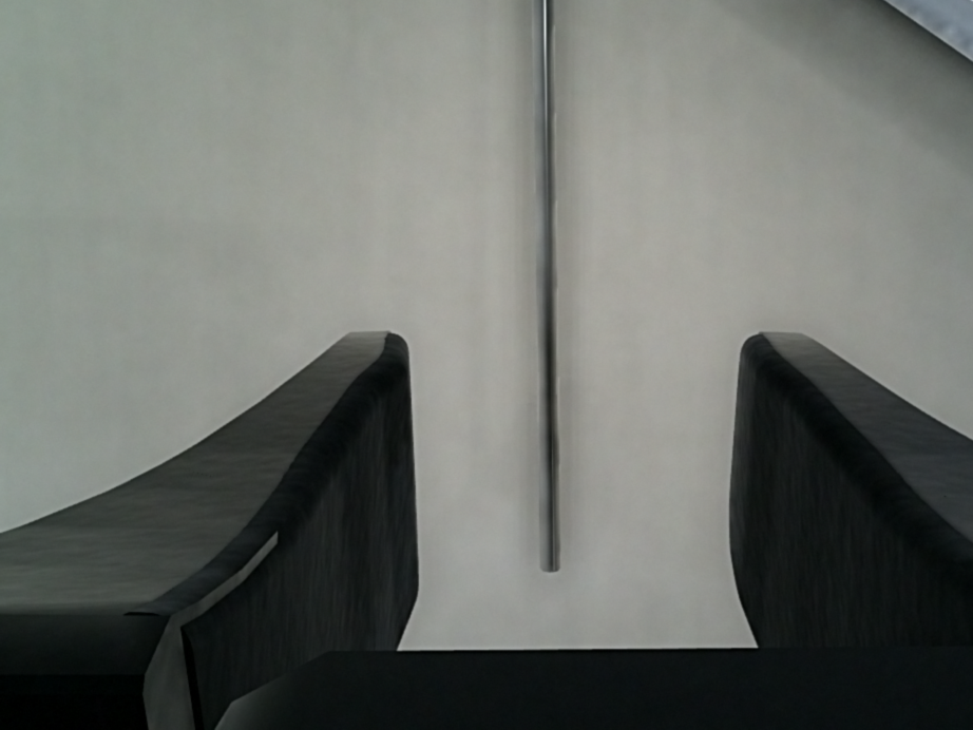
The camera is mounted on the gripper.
### you're the gripper. is the metal skewer at pixel (549, 173) less than 2 inches from your fingertips? Yes or no?
yes

### you're the gripper. is the spot at (709, 262) less than 3 inches from your fingertips? Yes or no?
yes

### you're the gripper. is the spot at (631, 311) less than 0.9 inches from your fingertips? Yes or no?
no

